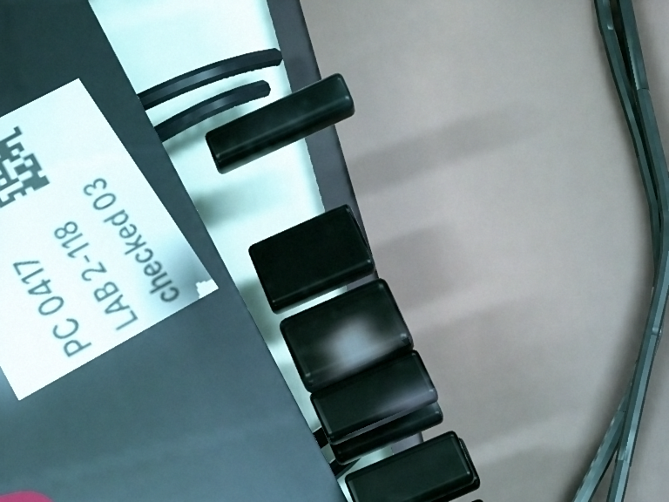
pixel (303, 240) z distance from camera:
53.6 centimetres
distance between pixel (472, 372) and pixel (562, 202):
5.5 centimetres
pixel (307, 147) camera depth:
58.4 centimetres
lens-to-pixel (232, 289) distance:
52.4 centimetres
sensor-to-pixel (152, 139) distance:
53.6 centimetres
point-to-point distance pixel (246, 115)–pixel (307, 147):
5.8 centimetres
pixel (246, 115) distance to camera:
52.8 centimetres
